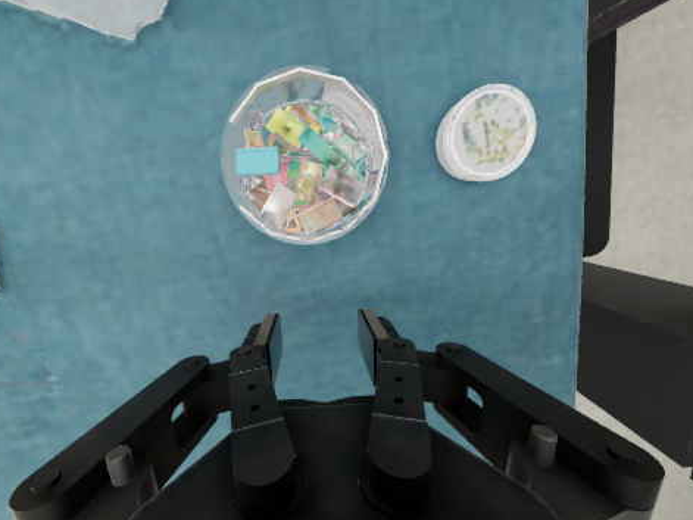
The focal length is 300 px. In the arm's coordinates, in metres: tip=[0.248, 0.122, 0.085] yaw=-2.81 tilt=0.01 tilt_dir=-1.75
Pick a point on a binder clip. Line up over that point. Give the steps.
Binder clip: at (258, 161)
Where the gripper would land: (315, 279)
Gap right in the image ≈ -0.031 m
Gap up in the image ≈ 0.090 m
Image right, in the arm's axes = (cos(yaw), sin(yaw)) = (cos(-2.81), sin(-2.81)) = (-0.946, -0.326)
Image up, in the arm's axes = (-sin(yaw), cos(yaw)) = (0.326, -0.946)
Move = gap right × image right + gap up × image up = -0.031 × (-0.946, -0.326) + 0.090 × (0.326, -0.946) = (0.059, -0.075) m
New position = tip + move = (0.248, 0.122) + (0.059, -0.075) = (0.307, 0.047) m
Distance to move = √(0.059² + (-0.075)²) = 0.095 m
Already lined up (within 0.02 m)? 0.095 ≥ 0.02, so no
